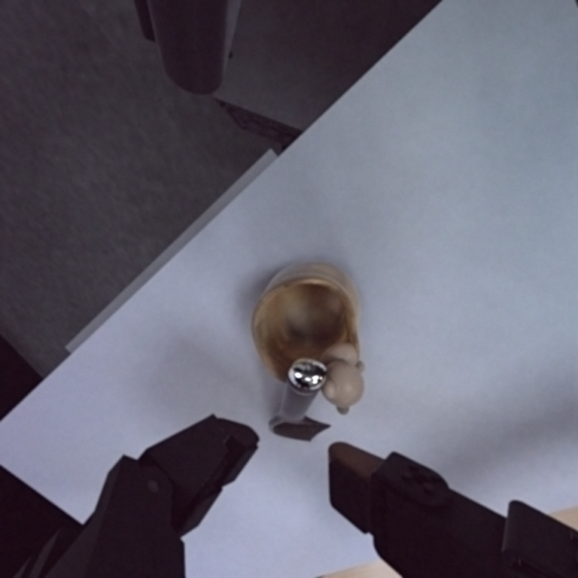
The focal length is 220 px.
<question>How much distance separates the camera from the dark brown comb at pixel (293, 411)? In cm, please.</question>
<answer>15.0 cm</answer>
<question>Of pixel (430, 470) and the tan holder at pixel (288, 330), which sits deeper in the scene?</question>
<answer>The tan holder at pixel (288, 330)</answer>
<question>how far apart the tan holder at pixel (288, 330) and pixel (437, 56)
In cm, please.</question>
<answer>22.8 cm</answer>
